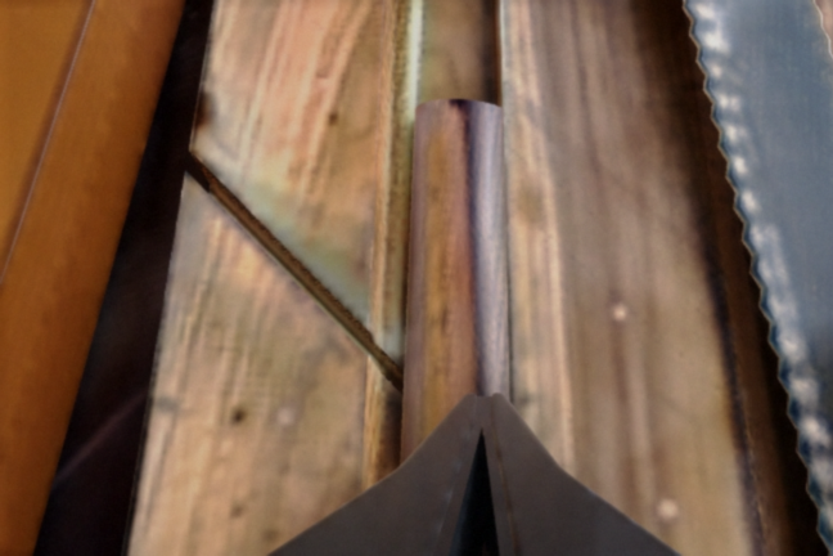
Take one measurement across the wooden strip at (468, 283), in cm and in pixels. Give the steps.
Actual size ≈ 1.7 cm
Edge pixels: (407, 281), (507, 285)
Size in the image = √((507 - 407)² + (285 - 281)²) = 100 px
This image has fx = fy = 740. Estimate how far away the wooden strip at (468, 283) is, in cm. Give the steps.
Distance = focal length × actual size / size in the image = 740 × 1.7 / 100 = 12.6 cm
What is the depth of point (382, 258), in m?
0.13
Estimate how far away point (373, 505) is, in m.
0.06
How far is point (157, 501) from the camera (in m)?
0.11
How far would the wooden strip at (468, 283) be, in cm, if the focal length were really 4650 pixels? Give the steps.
Distance = focal length × actual size / size in the image = 4650 × 1.7 / 100 = 79.0 cm
